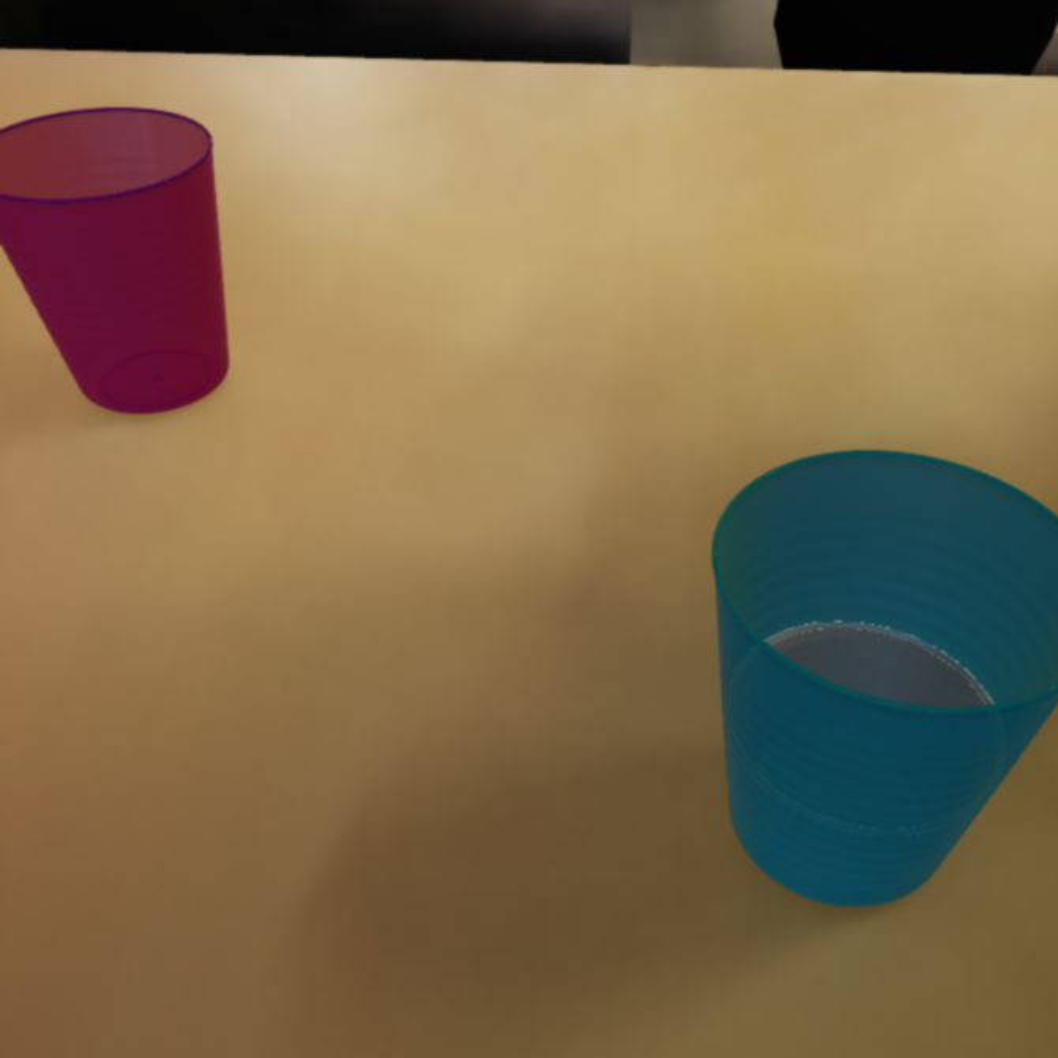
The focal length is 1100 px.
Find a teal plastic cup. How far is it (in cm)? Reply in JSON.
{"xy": [836, 735], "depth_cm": 19.8}
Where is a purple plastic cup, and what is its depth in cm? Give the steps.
Pixel: (111, 297)
Edge pixels: (100, 107), (123, 413)
Apparent size = √((123 − 100)² + (413 − 107)²) = 307 px
Physical size ≈ 10.3 cm
Depth = focal length × physical size / apparent size = 1100 × 10.3 / 307 = 36.9 cm
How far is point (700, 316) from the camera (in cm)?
44.7
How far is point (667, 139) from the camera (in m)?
0.58
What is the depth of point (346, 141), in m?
0.57
